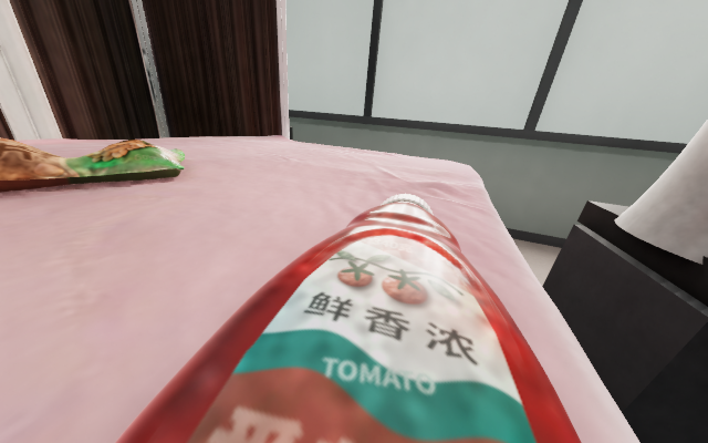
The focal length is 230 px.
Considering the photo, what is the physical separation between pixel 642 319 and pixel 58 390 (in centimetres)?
30.4

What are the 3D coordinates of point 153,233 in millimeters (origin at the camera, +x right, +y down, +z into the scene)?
(-134, 8, 154)

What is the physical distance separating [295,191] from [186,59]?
83.3cm

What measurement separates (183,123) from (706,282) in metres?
1.106

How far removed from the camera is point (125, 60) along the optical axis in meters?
0.634

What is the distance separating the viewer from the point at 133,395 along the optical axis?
6.8 centimetres

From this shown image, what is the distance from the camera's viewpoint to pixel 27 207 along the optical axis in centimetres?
17.2

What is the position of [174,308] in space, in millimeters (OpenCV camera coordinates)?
(-77, 37, 99)

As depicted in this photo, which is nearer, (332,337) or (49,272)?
(332,337)

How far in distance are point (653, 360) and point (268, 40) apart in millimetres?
1119

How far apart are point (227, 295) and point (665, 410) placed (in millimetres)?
282

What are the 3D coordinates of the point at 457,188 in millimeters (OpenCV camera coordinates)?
(148, -47, 330)

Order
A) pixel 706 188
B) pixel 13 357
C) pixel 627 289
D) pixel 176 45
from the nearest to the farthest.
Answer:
pixel 13 357
pixel 706 188
pixel 627 289
pixel 176 45

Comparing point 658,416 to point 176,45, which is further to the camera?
point 176,45

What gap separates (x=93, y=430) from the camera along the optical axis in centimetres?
6.0

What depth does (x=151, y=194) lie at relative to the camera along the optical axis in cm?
21.7

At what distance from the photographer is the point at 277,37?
2.735 ft

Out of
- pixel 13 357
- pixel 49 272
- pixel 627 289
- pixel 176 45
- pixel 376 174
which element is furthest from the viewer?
pixel 176 45

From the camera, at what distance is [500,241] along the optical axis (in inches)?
7.08

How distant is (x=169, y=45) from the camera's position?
717 mm

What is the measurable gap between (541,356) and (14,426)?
0.540 feet

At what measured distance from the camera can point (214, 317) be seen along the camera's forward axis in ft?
0.318

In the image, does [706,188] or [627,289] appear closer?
[706,188]
